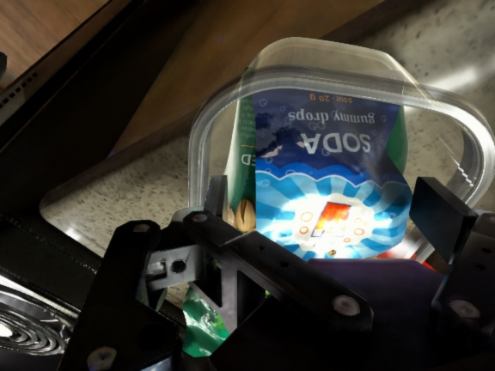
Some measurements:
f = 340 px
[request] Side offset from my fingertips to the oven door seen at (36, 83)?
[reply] 279 millimeters left
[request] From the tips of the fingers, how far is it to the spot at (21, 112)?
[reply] about 358 millimeters
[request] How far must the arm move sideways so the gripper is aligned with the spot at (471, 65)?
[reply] 90 millimeters right
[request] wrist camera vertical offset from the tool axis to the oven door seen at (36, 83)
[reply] 8 millimeters up
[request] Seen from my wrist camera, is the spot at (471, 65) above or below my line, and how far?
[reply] 51 millimeters up
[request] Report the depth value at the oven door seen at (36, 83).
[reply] about 400 millimeters
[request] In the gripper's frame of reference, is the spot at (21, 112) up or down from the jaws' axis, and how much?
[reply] 18 millimeters down
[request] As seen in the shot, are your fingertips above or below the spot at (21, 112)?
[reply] below
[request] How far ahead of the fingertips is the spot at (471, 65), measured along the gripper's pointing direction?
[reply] about 43 millimeters
